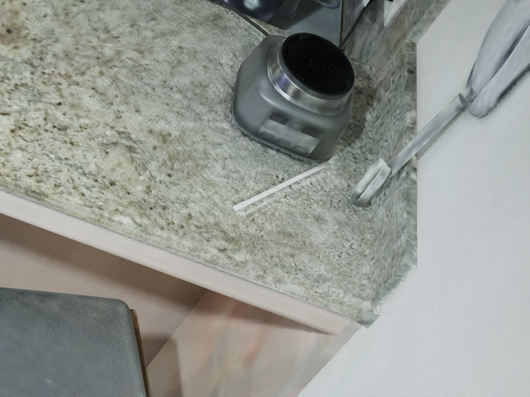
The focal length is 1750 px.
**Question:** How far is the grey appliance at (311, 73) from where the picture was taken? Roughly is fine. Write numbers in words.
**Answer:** two hundred fifty-seven centimetres

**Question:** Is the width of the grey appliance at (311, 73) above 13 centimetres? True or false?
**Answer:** true

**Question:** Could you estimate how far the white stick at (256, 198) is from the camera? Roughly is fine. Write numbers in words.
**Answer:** two hundred fifty-one centimetres

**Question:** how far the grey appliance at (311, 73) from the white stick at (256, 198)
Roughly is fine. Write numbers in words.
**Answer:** twenty-one centimetres

